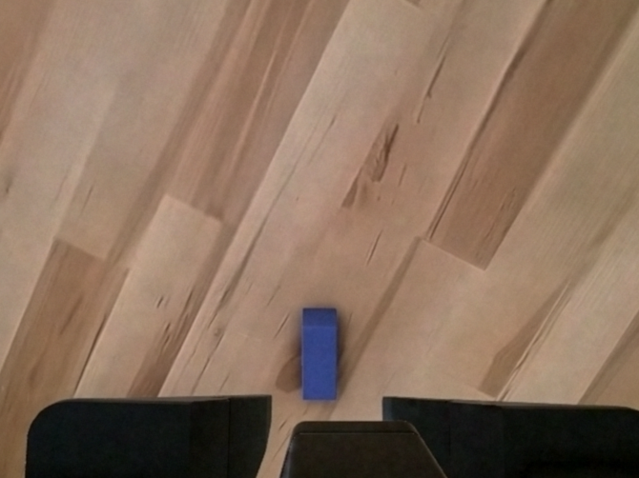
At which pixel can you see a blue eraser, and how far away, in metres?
(322, 337), 0.180 metres

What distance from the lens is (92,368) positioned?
7.40 inches

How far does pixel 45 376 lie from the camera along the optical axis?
0.19 metres

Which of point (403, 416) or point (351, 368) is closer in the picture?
point (403, 416)

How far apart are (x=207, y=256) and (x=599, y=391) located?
0.783 ft

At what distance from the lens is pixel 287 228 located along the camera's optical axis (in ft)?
0.60

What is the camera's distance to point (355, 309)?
0.616ft

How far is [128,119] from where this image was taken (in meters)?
0.17

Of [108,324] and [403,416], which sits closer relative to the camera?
[403,416]

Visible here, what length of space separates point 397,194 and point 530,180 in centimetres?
7.1

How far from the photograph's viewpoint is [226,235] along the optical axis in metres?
0.18

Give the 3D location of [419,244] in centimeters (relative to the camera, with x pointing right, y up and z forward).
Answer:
(5.5, -0.3, 18.5)

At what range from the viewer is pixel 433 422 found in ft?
0.27

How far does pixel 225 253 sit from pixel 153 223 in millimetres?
43

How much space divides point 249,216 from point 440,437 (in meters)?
0.14

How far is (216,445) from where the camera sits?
0.225 feet

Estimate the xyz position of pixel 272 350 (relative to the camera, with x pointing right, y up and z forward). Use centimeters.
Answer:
(-2.7, -6.5, 18.9)
